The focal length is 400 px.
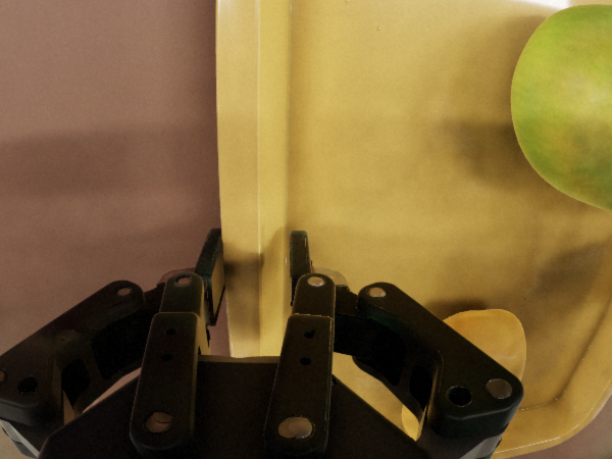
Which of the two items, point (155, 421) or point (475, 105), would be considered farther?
point (475, 105)

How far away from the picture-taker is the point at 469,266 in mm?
189

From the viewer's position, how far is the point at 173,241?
186 millimetres

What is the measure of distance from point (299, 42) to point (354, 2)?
1.07 inches

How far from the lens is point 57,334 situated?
8.9 cm

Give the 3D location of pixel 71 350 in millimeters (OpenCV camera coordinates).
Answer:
(-62, 33, 90)

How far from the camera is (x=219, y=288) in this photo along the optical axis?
0.491ft

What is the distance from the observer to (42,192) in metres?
0.169

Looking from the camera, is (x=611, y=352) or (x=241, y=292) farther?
(x=611, y=352)

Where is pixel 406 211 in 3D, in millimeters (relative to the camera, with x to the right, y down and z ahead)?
(45, -8, 174)

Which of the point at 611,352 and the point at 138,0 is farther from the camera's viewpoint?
the point at 611,352

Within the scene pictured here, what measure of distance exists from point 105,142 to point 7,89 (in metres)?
0.062

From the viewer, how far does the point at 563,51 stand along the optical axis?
3.97 inches

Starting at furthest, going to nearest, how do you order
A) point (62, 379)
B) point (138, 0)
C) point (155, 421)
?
point (138, 0)
point (62, 379)
point (155, 421)

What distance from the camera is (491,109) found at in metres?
0.155

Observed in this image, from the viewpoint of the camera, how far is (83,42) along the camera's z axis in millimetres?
141

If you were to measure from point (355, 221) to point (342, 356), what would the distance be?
0.268ft

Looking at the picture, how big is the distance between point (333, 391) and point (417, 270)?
117mm

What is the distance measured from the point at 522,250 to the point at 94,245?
0.223 meters

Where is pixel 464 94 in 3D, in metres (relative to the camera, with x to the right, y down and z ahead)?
(0.068, -0.056, 0.152)

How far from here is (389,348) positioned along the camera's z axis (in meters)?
0.125

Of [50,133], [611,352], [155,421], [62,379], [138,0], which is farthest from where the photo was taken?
[611,352]

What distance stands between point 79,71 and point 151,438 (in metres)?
0.156
